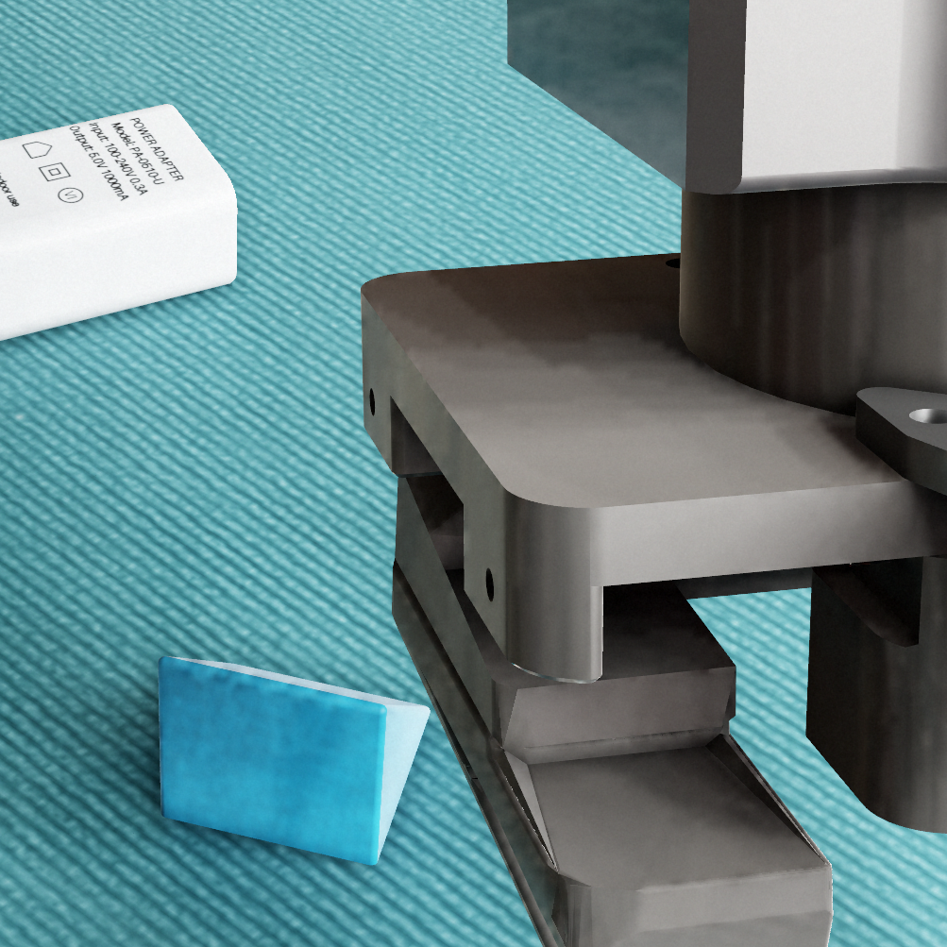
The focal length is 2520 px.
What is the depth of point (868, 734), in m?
0.187
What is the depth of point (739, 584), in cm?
22.9
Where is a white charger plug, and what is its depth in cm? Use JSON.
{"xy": [176, 210], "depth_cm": 38.1}
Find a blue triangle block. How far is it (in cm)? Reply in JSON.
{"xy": [309, 792], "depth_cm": 30.0}
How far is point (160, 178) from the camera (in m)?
0.384
